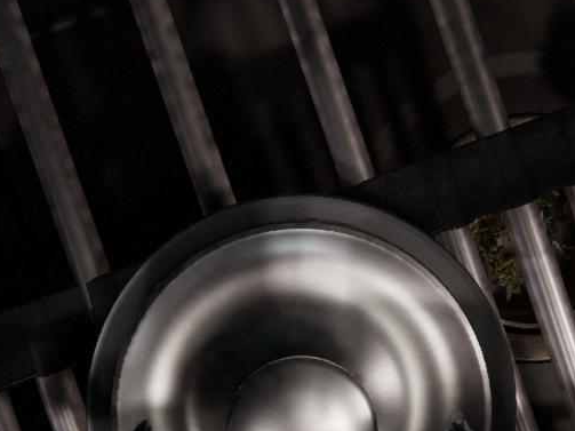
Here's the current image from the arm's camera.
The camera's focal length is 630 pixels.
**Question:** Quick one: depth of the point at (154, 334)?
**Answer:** It's roughly 5.1 inches from the lens.

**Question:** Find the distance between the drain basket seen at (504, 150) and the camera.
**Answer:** About 5.4 inches from the camera.

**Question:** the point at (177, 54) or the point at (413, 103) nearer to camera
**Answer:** Looks like the point at (177, 54).

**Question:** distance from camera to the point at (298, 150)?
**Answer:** The depth is 11.2 inches.

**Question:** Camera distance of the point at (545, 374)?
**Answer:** Around 11.4 inches.

